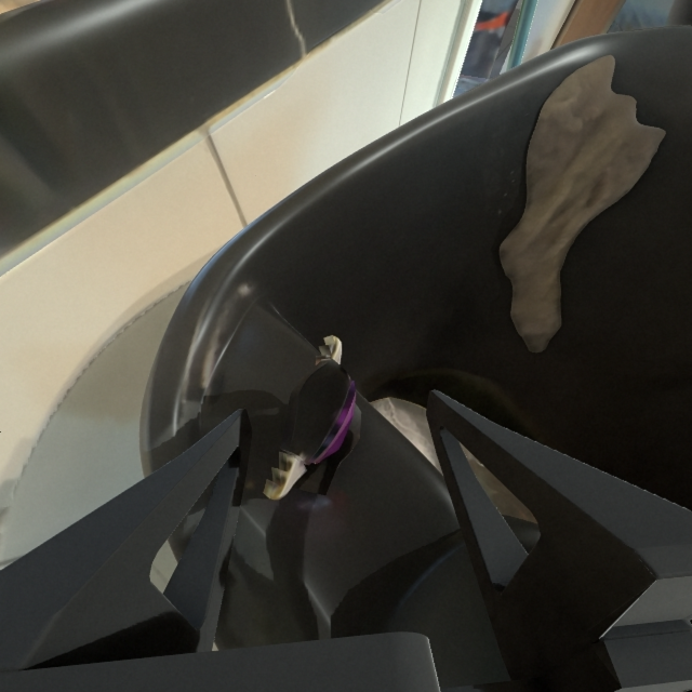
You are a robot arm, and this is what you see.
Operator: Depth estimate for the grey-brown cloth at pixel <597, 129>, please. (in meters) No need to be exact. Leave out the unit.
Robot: 0.25
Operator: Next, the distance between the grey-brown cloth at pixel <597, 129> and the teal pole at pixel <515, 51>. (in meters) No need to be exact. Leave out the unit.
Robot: 0.48
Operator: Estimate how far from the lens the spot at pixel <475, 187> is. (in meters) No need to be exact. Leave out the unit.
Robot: 0.28
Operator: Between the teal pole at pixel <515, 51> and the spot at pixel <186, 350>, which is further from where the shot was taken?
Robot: teal pole at pixel <515, 51>
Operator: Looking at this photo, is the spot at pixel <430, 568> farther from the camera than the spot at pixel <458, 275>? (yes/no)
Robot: no
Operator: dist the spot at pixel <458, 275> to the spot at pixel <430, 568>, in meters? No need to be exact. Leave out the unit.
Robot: 0.30
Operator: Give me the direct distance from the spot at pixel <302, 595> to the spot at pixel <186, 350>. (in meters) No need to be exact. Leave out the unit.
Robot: 0.13
